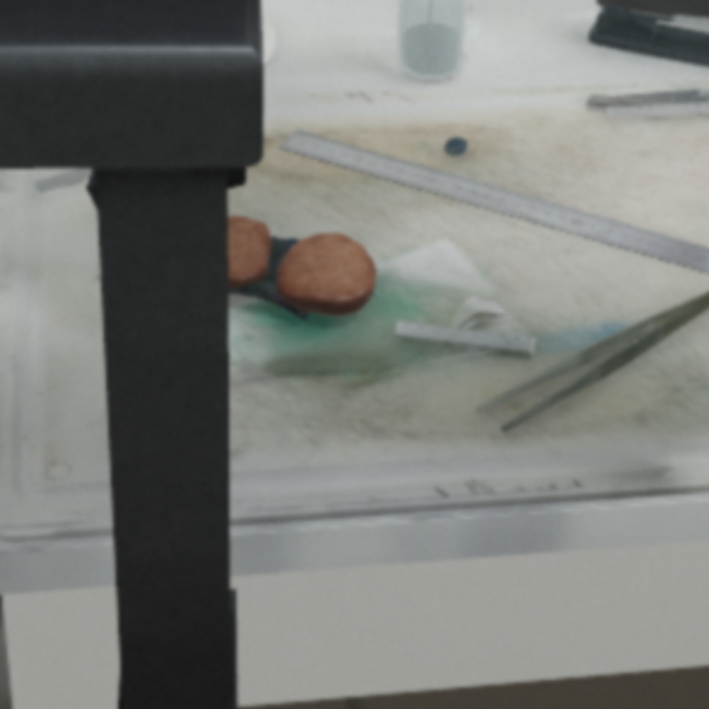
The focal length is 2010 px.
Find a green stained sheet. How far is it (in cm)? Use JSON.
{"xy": [401, 280], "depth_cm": 116.8}
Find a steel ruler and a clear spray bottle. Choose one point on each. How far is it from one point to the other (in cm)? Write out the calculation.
Steel ruler: at (553, 215), depth ≈ 123.3 cm
Clear spray bottle: at (425, 30), depth ≈ 135.5 cm
Difference across the image ≈ 14.6 cm
Depth difference = 135.5 − 123.3 = 12.2 cm
Straight-line distance = √(difference across the image² + depth difference²) = √(14.6² + 12.2²) = 19.0 cm
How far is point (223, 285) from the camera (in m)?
0.643
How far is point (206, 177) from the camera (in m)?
0.620
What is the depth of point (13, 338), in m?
1.109
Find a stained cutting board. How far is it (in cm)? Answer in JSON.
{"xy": [297, 454], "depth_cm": 104.0}
